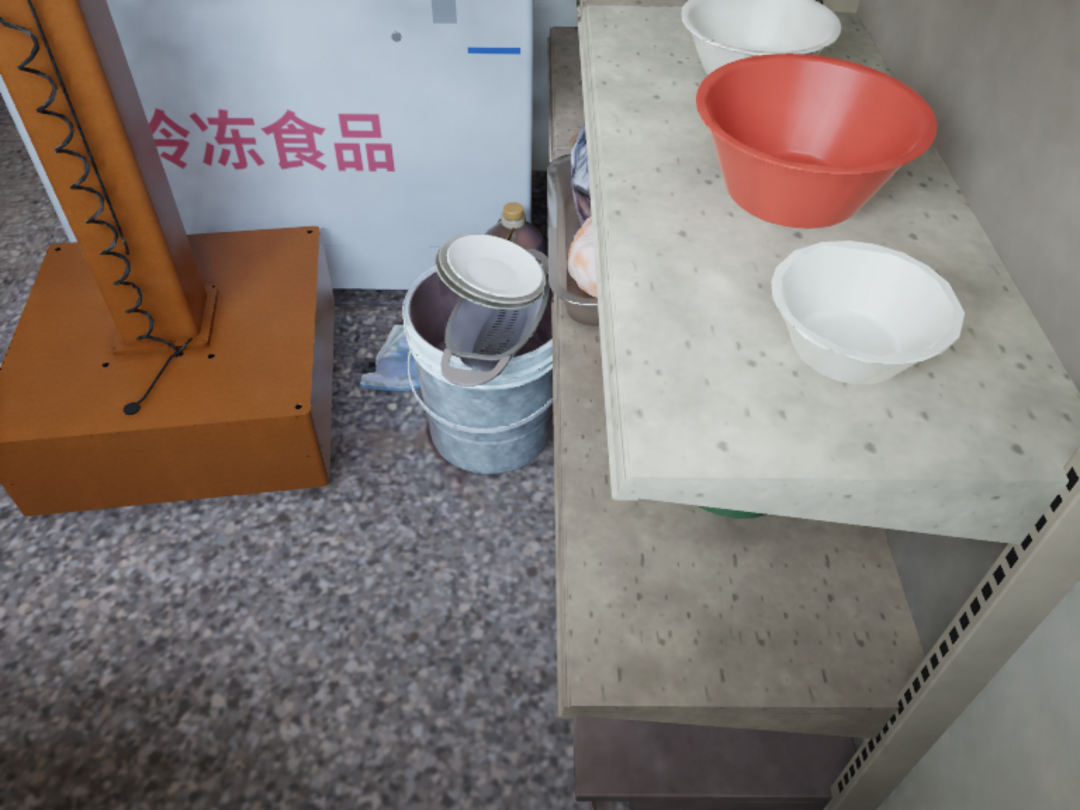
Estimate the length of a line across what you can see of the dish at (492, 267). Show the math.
Actual size ≈ 17.5 cm
Edges: (447, 250), (541, 281)
Apparent size = √((541 − 447)² + (281 − 250)²) = 99 px
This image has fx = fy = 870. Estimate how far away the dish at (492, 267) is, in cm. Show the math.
Depth = focal length × actual size / apparent size = 870 × 17.5 / 99 = 153.8 cm
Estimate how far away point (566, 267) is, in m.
1.52
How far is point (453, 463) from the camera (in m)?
1.76
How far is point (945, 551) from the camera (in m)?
0.99
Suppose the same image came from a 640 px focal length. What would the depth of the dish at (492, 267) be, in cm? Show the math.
Depth = focal length × actual size / apparent size = 640 × 17.5 / 99 = 113.1 cm
